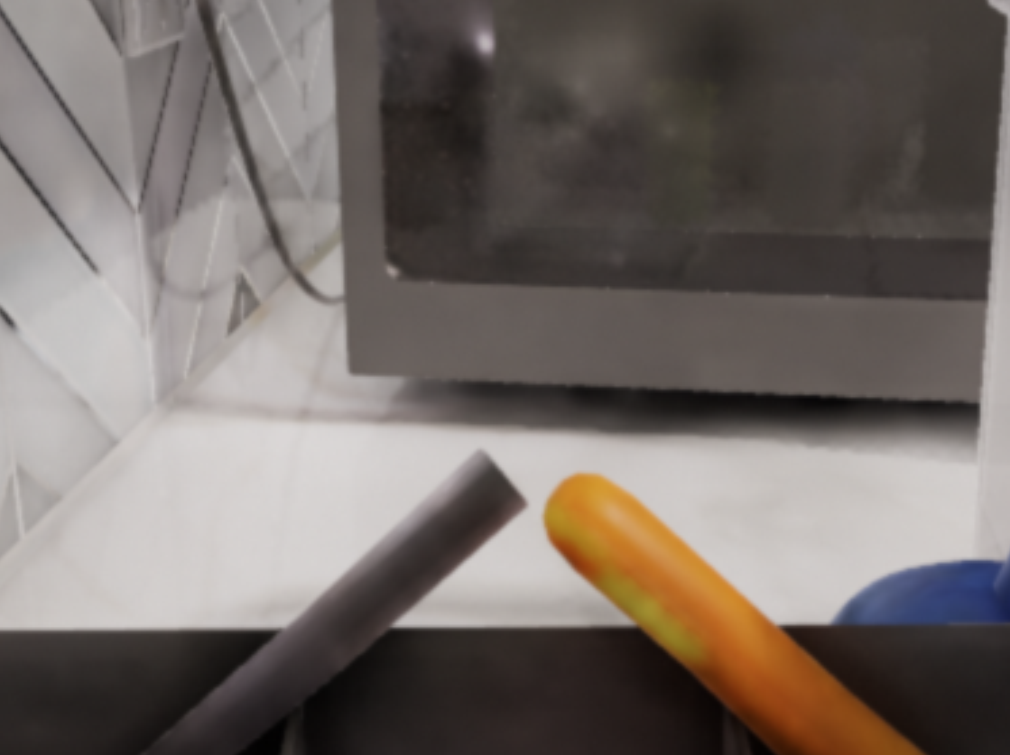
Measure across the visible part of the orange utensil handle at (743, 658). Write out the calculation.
Real size ≈ 1.5 cm
Edges: (714, 692), (774, 624)
Size in pixels = √((774 - 714)² + (692 - 624)²) = 91 px
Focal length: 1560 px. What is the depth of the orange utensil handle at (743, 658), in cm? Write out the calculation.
Distance from the camera = focal length · real size / size in pixels = 1560 · 1.5 / 91 = 25.7 cm
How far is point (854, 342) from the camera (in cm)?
75.5
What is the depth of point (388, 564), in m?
0.258
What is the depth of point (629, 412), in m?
0.815
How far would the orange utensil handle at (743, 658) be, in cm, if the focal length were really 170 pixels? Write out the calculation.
Distance from the camera = focal length · real size / size in pixels = 170 · 1.5 / 91 = 2.8 cm
